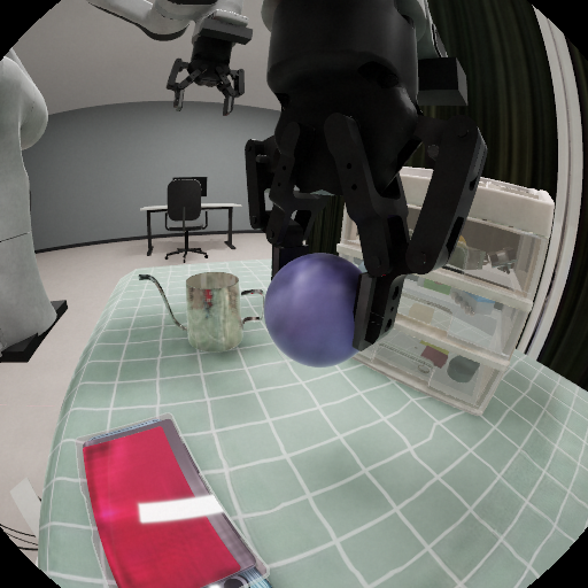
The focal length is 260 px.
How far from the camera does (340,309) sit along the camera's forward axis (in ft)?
0.366

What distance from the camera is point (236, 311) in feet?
0.952

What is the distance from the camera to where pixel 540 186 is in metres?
0.393

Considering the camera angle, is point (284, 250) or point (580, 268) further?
point (580, 268)

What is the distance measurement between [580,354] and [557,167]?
46.8cm

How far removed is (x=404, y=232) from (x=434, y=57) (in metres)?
0.126

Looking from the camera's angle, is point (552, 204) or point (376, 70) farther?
point (552, 204)

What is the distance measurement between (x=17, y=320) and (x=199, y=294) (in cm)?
27.8

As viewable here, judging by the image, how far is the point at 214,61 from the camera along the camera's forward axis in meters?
0.321

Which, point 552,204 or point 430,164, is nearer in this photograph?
point 430,164

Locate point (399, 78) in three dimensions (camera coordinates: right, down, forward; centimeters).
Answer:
(4.1, -8.3, 7.0)

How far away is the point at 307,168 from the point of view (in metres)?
0.114

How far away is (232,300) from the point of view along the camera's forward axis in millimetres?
281

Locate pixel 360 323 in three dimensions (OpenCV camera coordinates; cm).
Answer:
(2.9, 1.3, 11.1)

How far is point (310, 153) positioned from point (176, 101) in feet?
1.310

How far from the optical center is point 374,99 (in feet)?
0.258

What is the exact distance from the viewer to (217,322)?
0.275 metres
